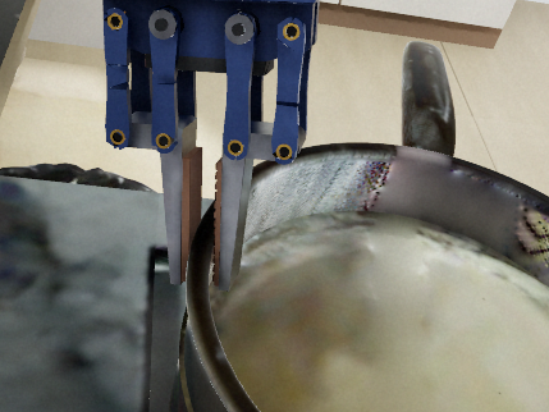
Give the 3D distance separating the spot at <205, 44> and the spot at <204, 111>. Roughly is fine. 181 cm
Distance of the spot at <369, 207> from camera < 50 cm? Reply YES or NO. YES
From the camera's point of view, is the spot at <233, 146> or the spot at <69, 10> farther away? the spot at <69, 10>
I want to know how far the spot at <314, 396> is from the camera. Roughly is fine. 31 cm
Give the depth of the spot at <204, 111> relative to the camera. Roughly is fine. 206 cm
Looking at this photo, what's the depth of the spot at <489, 238>? Roughly is fine. 40 cm
How far back from the lens is the spot at <205, 44>? Roughly is fine. 27 cm
